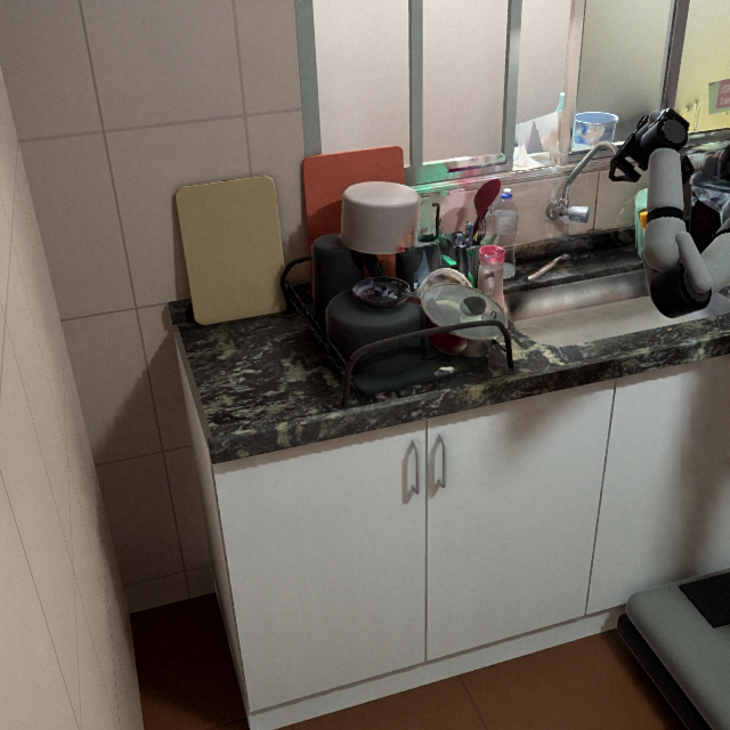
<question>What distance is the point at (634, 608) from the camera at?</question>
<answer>Around 2.2 m.</answer>
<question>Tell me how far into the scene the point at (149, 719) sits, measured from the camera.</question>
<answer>Around 2.2 m.</answer>
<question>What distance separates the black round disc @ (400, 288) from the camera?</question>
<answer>Around 1.9 m.</answer>
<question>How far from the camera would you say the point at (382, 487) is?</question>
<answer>Around 1.9 m.</answer>
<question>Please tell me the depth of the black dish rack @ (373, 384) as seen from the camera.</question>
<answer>Around 1.8 m.</answer>
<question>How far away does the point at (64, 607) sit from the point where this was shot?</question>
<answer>Around 1.1 m.</answer>
